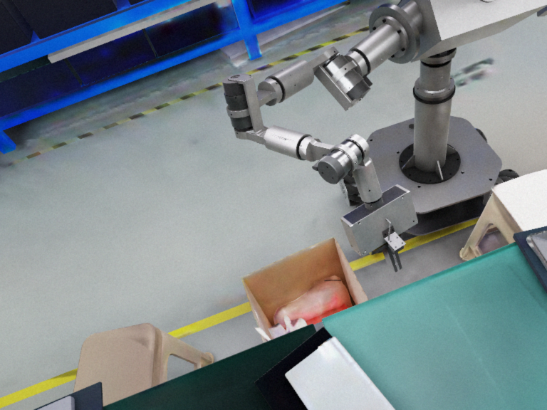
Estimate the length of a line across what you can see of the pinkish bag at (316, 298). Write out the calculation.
True size ≈ 30.0 cm
Edges: (274, 313), (346, 289)
Size in the image = √((346 - 274)² + (313 - 289)²) = 76 px
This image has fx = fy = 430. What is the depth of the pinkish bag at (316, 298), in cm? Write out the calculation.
Depth = focal length · true size / size in the image = 430 · 30.0 / 76 = 169.7 cm
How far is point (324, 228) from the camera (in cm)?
215.8
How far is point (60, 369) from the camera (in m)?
2.014
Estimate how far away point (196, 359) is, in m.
1.714
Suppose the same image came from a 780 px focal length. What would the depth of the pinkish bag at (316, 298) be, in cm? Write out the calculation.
Depth = focal length · true size / size in the image = 780 · 30.0 / 76 = 307.9 cm
